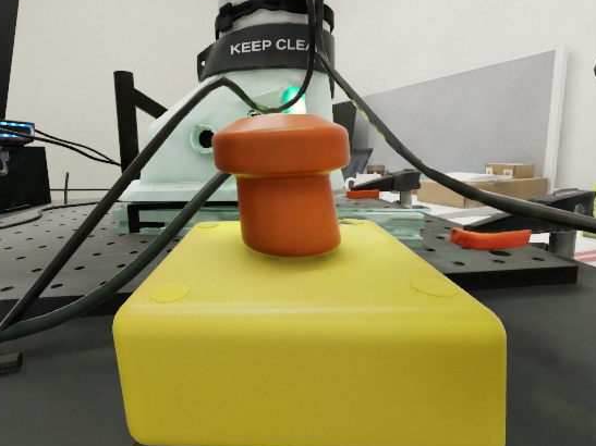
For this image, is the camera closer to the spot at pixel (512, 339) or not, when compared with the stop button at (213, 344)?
no
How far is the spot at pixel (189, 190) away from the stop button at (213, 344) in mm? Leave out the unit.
192
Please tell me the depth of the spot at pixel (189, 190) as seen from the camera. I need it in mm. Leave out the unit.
227
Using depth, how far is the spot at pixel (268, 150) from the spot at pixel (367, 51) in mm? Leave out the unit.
2283
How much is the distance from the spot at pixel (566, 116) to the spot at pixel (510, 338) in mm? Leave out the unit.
1481
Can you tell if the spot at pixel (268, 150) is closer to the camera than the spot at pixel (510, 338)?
yes
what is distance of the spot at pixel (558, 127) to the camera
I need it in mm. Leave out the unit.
1248
